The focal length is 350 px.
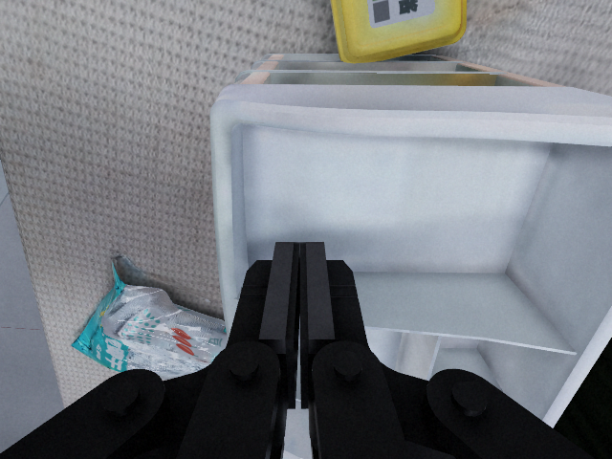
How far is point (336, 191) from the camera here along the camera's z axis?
16.3cm

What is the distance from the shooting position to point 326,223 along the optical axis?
0.171m

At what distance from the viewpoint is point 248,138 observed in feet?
0.492

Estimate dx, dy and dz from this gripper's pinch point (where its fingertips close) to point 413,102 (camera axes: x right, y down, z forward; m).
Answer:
(0.037, -0.056, 0.017)

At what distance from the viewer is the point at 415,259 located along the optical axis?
18.2 centimetres

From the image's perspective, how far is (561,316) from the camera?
5.84 inches

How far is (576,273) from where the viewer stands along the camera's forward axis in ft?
0.461

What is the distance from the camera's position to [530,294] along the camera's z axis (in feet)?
0.548

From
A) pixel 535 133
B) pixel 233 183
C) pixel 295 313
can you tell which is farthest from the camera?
pixel 233 183

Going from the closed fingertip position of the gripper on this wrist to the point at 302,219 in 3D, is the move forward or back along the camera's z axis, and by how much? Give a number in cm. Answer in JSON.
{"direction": "forward", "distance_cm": 7.3}

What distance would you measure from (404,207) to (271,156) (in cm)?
6.7

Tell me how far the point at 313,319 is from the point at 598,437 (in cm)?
83.1

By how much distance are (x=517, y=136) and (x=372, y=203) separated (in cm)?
7.1

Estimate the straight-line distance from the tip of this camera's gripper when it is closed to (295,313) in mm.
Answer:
25

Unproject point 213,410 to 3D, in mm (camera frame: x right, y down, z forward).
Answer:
(-14, 27, 53)

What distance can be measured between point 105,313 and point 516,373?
420 mm

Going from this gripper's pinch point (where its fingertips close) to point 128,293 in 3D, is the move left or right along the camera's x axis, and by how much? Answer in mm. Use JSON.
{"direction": "left", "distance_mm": 209}

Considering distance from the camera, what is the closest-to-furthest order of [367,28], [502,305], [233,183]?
1. [233,183]
2. [502,305]
3. [367,28]

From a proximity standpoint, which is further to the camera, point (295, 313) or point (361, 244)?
point (361, 244)

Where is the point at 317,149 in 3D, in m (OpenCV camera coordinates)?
(0.005, -0.035, 0.152)

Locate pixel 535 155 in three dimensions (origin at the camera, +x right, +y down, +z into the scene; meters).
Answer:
(0.101, -0.032, 0.153)

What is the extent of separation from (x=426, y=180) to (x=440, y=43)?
0.138m

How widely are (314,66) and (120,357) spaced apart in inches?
17.04

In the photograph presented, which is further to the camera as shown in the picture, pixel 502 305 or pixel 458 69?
pixel 458 69

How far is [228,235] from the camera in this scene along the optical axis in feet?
0.490

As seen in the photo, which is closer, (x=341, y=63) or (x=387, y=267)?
(x=387, y=267)

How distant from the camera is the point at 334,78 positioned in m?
0.195
